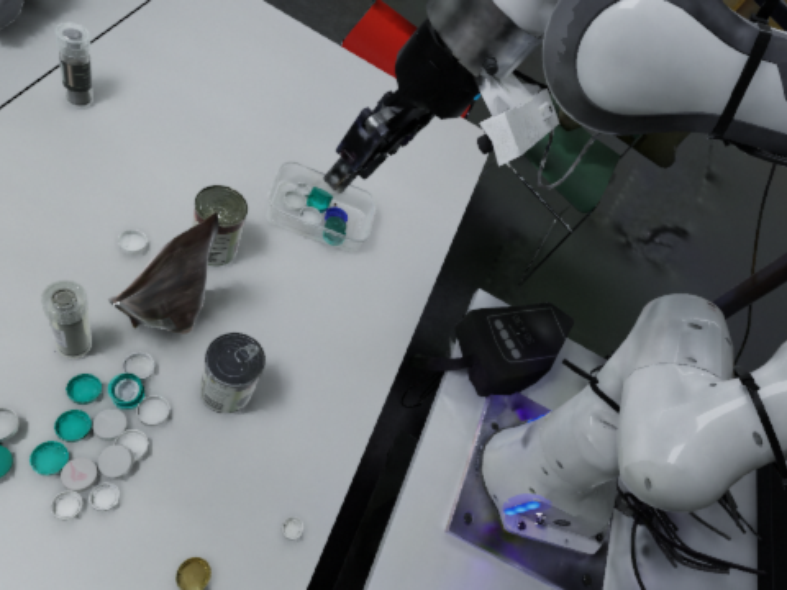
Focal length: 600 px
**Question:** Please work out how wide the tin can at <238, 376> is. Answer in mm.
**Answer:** It's about 69mm across.

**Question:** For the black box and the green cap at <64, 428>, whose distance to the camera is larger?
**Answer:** My answer is the black box.

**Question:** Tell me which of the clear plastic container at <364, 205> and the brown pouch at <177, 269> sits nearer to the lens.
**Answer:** The brown pouch, I think.

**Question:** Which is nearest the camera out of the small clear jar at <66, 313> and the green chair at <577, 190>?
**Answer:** That would be the small clear jar.

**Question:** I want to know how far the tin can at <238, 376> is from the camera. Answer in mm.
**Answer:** 762mm from the camera.

